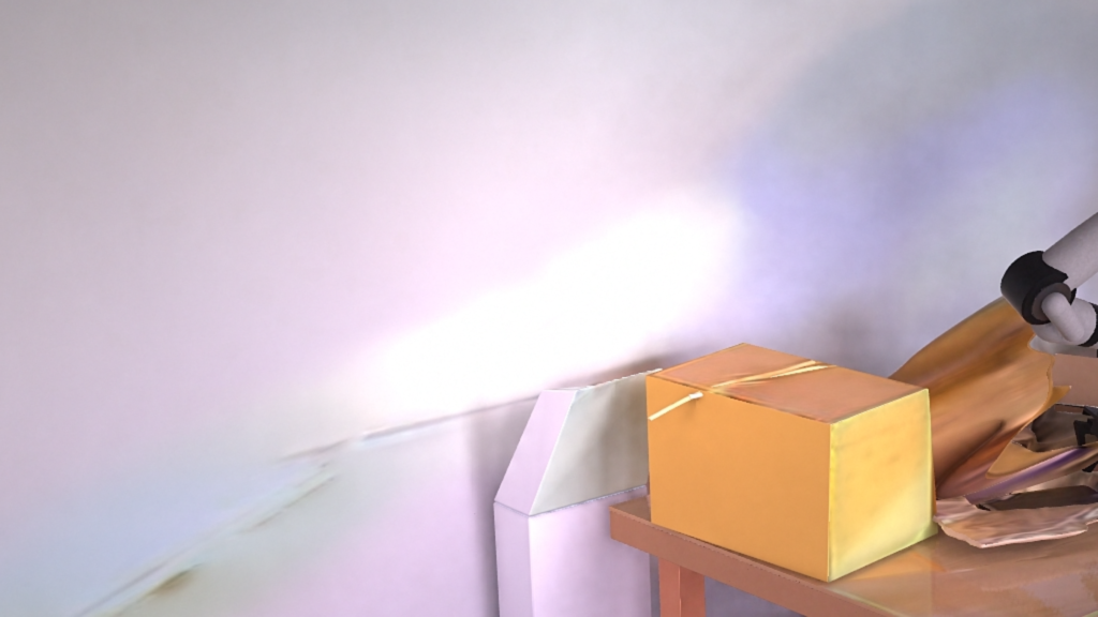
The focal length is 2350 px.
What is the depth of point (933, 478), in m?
3.469
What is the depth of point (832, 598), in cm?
330.3
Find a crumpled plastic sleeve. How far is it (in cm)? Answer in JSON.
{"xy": [1040, 521], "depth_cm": 344.5}
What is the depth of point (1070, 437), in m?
3.654
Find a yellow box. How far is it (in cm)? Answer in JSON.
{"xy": [834, 434], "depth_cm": 328.2}
